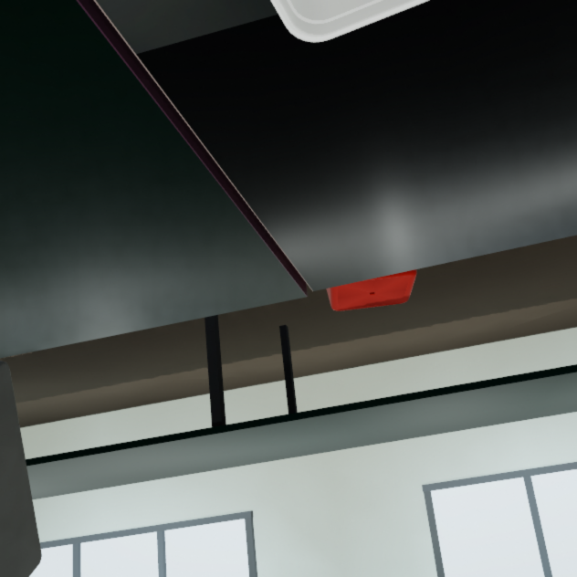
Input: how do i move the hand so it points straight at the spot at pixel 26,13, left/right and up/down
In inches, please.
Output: 8.6 left, 5.1 up
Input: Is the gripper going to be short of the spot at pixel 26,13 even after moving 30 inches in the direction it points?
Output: No
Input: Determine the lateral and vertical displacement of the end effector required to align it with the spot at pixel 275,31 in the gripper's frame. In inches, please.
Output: 2.4 left, 5.1 up
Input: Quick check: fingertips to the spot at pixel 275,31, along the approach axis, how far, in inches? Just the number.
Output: 16.7
